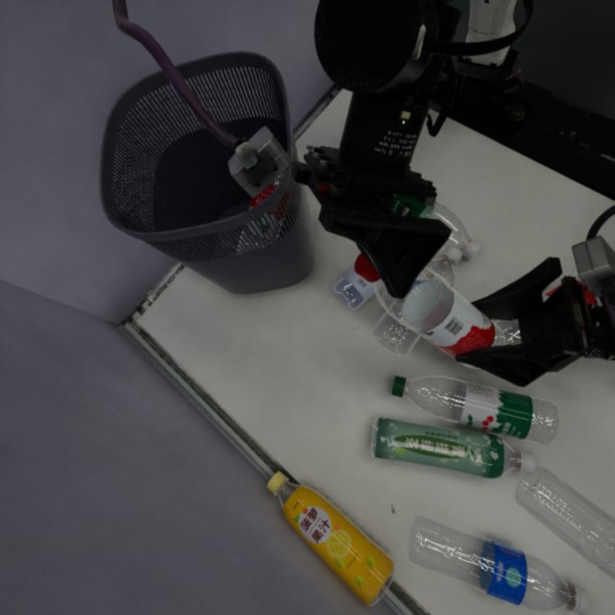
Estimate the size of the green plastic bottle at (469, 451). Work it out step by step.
Physical span ≈ 21.1 cm
Edge pixels: (372, 436), (524, 461)
Span in the image = sqrt((524 - 372)^2 + (461 - 436)^2) = 154 px
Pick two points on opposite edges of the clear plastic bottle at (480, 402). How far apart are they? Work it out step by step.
Physical span ≈ 6.2 cm
Edge pixels: (475, 427), (485, 386)
Span in the image = sqrt((485 - 475)^2 + (427 - 386)^2) = 42 px
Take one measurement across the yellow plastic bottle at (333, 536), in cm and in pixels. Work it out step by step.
Physical span ≈ 6.4 cm
Edge pixels: (317, 553), (350, 519)
Span in the image = sqrt((350 - 317)^2 + (553 - 519)^2) = 47 px
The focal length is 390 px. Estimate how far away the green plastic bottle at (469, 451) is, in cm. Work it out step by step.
Distance = focal length * physical span / span in the image = 390 * 21.1 / 154 = 53.4 cm
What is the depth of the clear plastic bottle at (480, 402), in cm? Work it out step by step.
Distance = focal length * physical span / span in the image = 390 * 6.2 / 42 = 57.6 cm
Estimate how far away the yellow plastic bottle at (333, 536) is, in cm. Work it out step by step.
Distance = focal length * physical span / span in the image = 390 * 6.4 / 47 = 53.1 cm
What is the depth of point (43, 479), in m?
0.293
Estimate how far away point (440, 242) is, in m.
0.298
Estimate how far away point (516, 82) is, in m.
0.748
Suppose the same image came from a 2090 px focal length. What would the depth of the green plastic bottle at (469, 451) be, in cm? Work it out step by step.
Distance = focal length * physical span / span in the image = 2090 * 21.1 / 154 = 286.4 cm
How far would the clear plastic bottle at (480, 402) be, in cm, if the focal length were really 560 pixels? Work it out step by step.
Distance = focal length * physical span / span in the image = 560 * 6.2 / 42 = 82.7 cm
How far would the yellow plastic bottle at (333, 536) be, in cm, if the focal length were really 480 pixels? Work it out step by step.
Distance = focal length * physical span / span in the image = 480 * 6.4 / 47 = 65.4 cm
